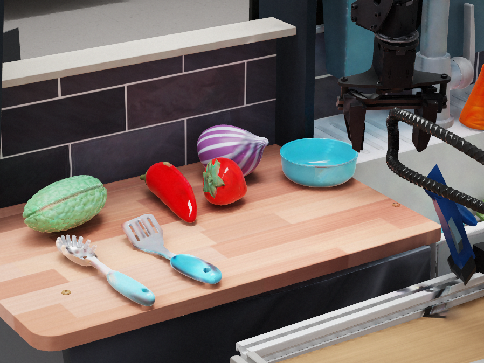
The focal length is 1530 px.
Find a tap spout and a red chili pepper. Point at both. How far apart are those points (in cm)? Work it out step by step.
Tap spout: pixel (436, 40), depth ≈ 153.1 cm
Red chili pepper: pixel (163, 175), depth ≈ 136.7 cm
Gap in the image plane ≈ 30.3 cm
Depth gap = 153.1 - 136.7 = 16.4 cm
Straight-line distance = √(gap in the image plane² + depth gap²) = √(30.3² + 16.4²) = 34.5 cm
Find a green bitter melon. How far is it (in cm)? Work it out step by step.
Location: (59, 204)
Edges: (56, 181), (74, 227)
Apparent size = √((74 - 56)² + (227 - 181)²) = 49 px
Actual size ≈ 4.3 cm
Distance from the camera = focal length × actual size / apparent size = 1530 × 4.3 / 49 = 134.3 cm
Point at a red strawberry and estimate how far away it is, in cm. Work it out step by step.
Location: (225, 180)
Edges: (214, 158), (230, 203)
Apparent size = √((230 - 214)² + (203 - 158)²) = 48 px
Actual size ≈ 4.3 cm
Distance from the camera = focal length × actual size / apparent size = 1530 × 4.3 / 48 = 137.1 cm
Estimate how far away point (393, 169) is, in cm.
119.8
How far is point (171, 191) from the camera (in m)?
1.351
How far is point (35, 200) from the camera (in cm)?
128.7
